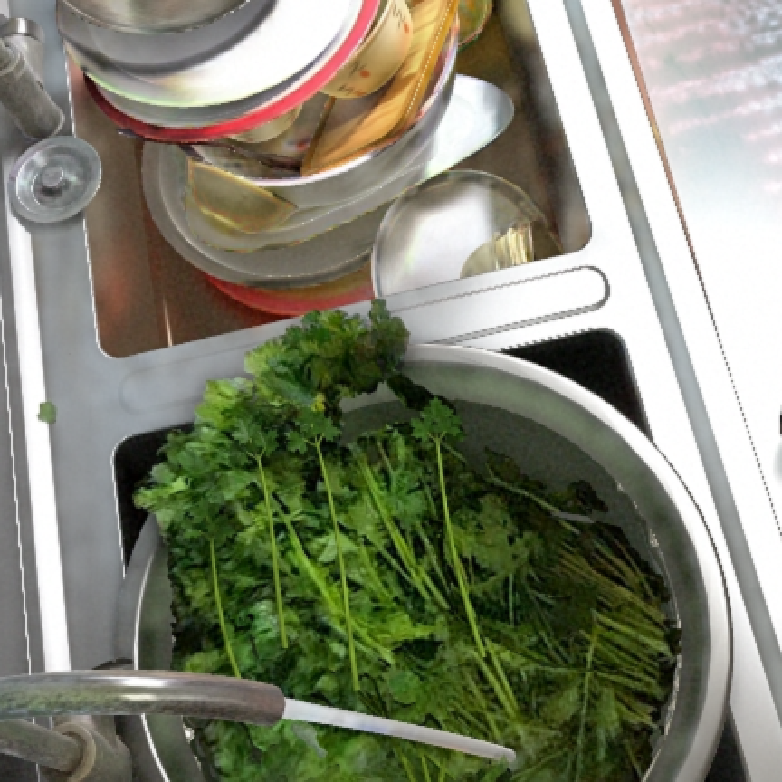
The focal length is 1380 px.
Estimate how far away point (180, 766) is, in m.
1.007
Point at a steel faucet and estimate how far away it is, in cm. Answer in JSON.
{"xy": [31, 102], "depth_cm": 118.5}
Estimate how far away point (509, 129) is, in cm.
141.5
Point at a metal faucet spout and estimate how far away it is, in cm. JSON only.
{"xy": [0, 728], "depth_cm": 80.8}
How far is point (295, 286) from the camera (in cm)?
130.6
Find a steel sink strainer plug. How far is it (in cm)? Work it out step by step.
Location: (46, 189)
Edges: (20, 214), (89, 144)
Span in the image = sqrt((89 - 20)^2 + (214 - 144)^2) = 98 px
Actual span ≈ 8.6 cm
Depth = focal length * actual span / span in the image = 1380 * 8.6 / 98 = 121.1 cm
